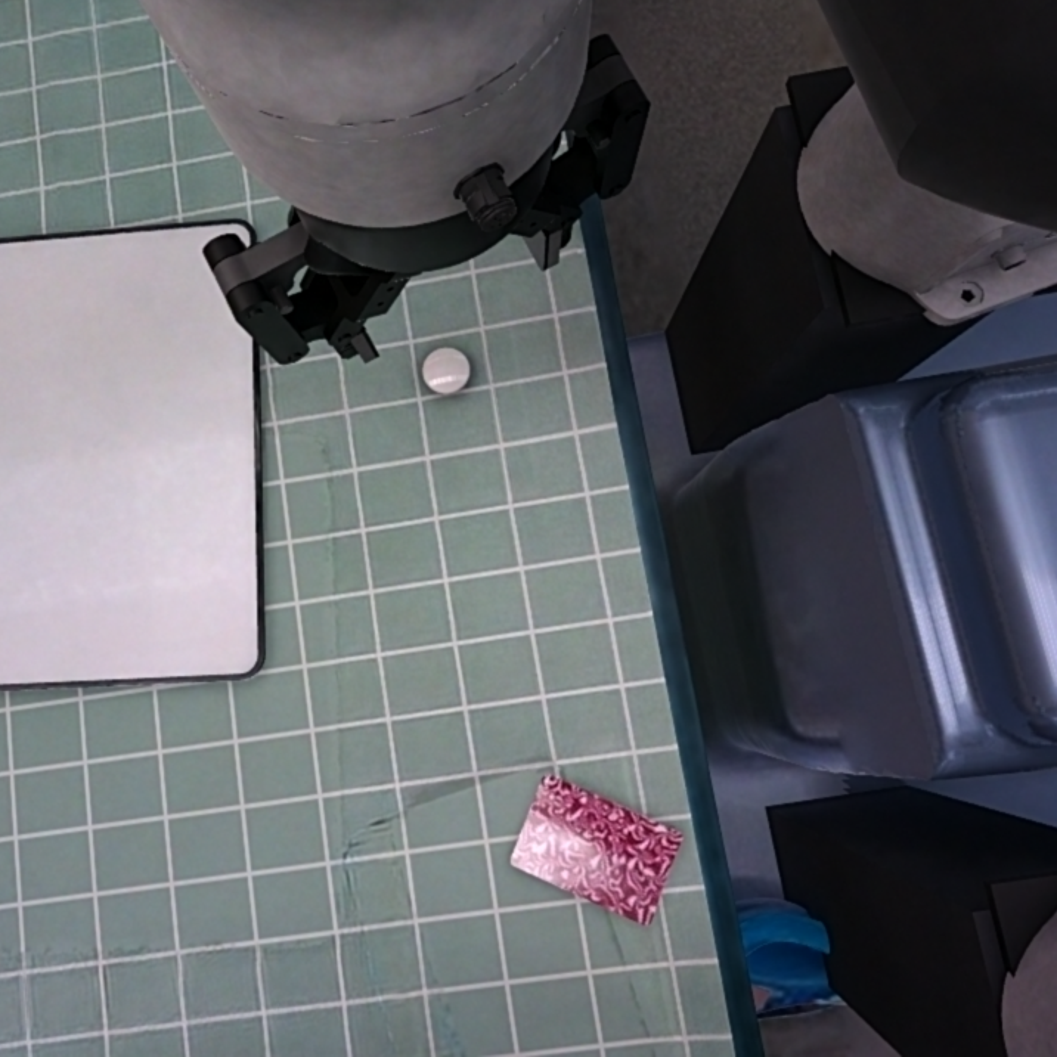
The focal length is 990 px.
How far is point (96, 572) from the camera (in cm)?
61.9
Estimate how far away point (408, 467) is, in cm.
61.9
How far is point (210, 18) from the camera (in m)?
0.16
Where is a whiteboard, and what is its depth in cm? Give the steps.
Pixel: (83, 394)
Edges: (80, 230), (88, 687)
Size in pixels = sqrt((88 - 80)^2 + (687 - 230)^2) = 457 px
True size: about 30.0 cm
Depth = focal length * true size / size in pixels = 990 * 30.0 / 457 = 65.0 cm
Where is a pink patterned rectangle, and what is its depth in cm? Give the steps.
Pixel: (623, 874)
Edges: (527, 818), (665, 880)
Size in pixels = sqrt((665 - 527)^2 + (880 - 818)^2) = 151 px
True size: about 8.5 cm
Depth = focal length * true size / size in pixels = 990 * 8.5 / 151 = 55.7 cm
